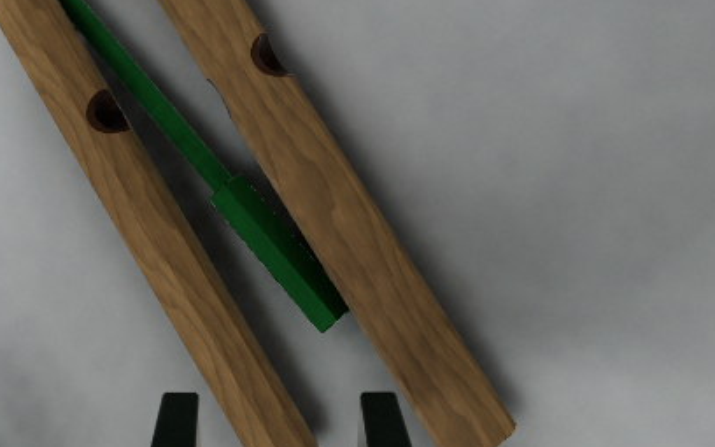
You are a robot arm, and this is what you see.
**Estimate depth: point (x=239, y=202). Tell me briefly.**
0.183m, roughly.

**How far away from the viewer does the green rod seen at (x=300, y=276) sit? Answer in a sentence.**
It's roughly 0.181m from the lens.

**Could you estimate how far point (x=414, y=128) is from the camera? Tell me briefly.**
Around 0.177m.

